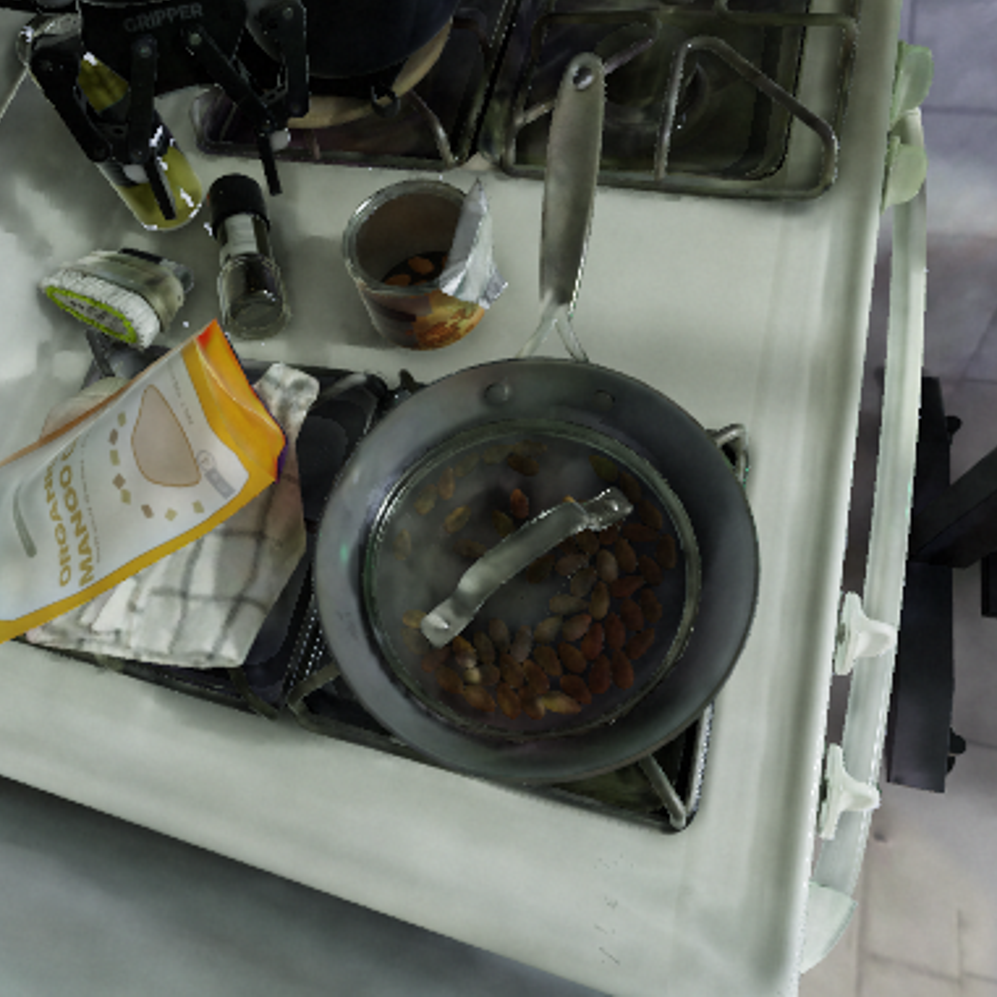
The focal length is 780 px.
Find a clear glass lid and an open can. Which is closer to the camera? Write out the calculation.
Clear glass lid: pixel (501, 629), depth ≈ 37.4 cm
Open can: pixel (385, 223), depth ≈ 50.5 cm
Compare the depths: 37.4 < 50.5
Answer: clear glass lid
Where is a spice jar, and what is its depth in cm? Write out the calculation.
Position in the image: (252, 307)
Opposite edges: (239, 212), (260, 339)
Apparent size = √((260 - 239)² + (339 - 212)²) = 129 px
True size ≈ 8.9 cm
Depth = focal length · true size / apparent size = 780 · 8.9 / 129 = 53.8 cm
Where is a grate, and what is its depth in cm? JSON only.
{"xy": [773, 19], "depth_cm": 50.3}
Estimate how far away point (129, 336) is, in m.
0.54
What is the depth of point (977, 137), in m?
1.52
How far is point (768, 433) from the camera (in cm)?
44.9
